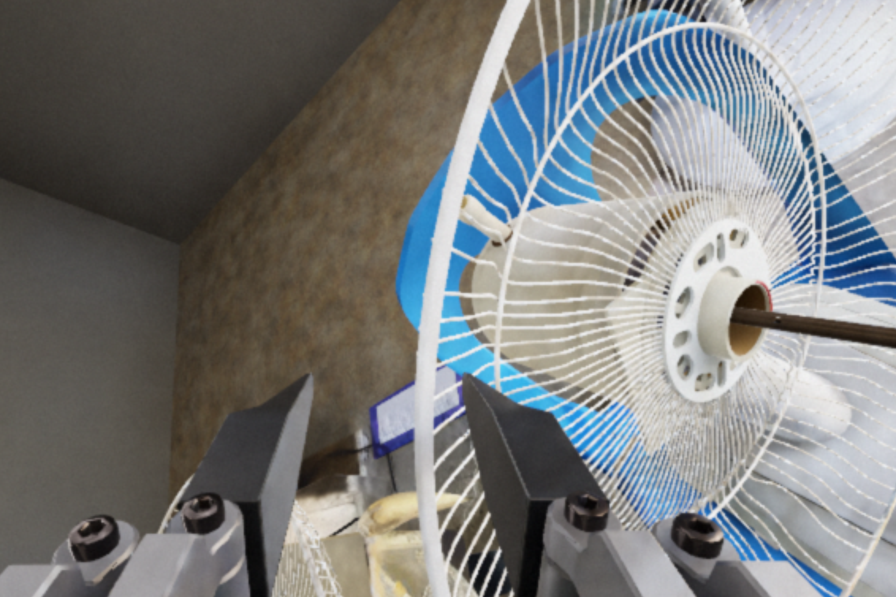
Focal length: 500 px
What is the depth gap between the gripper fingertips and the spot at pixel [675, 333], along the approach direction only? Tell me briefly.
Answer: 102 millimeters in the pointing direction.
How far should the hand move laterally to line up with the spot at pixel [675, 333]? Tell me briefly.
Answer: Estimate: 140 millimeters to the right.
